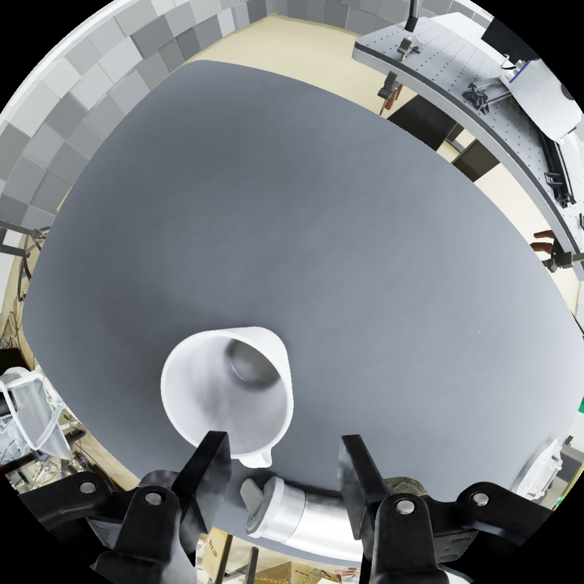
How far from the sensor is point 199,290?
0.833 ft

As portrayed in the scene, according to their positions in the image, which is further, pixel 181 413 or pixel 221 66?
pixel 221 66

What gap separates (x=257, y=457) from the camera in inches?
5.56

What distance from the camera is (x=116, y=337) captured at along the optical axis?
9.87 inches

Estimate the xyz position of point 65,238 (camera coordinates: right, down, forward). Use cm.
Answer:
(-38.6, -9.1, 26.2)

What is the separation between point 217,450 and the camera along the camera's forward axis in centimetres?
6.3

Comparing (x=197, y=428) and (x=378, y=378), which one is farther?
(x=378, y=378)

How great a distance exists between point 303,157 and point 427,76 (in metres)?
0.268

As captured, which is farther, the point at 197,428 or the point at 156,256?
the point at 156,256

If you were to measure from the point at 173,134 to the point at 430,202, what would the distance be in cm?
38.5

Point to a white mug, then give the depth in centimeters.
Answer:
(203,385), 17.7 centimeters

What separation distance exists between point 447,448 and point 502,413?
122 millimetres

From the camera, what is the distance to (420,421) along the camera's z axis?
0.789 feet

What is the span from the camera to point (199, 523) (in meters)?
0.040

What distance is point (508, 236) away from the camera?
25.6 cm

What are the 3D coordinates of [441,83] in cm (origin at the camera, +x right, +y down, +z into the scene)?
(24.0, -33.4, 21.5)

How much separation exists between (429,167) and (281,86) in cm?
26.1

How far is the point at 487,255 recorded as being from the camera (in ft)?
0.835
